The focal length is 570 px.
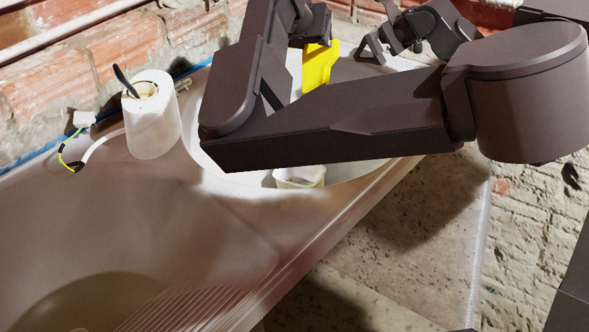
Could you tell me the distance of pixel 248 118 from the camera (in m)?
0.726

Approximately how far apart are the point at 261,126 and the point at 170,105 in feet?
1.399

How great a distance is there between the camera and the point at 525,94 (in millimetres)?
523

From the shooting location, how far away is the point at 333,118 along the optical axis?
2.119ft

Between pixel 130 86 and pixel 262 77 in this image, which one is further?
pixel 130 86

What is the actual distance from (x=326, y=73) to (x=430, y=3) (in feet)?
0.763

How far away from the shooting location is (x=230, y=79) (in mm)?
763

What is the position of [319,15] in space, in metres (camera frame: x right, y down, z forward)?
(0.046, -0.271, 1.028)

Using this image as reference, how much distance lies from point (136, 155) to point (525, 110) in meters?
0.777

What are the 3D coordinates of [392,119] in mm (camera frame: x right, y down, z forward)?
(105, -50, 615)

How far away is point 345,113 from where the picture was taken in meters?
0.641

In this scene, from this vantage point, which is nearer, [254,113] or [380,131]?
[380,131]

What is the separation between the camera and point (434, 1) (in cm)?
106.7

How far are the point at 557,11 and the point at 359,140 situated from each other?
9.80 inches

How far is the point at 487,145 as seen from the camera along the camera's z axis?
1.907ft

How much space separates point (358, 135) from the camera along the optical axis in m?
0.637

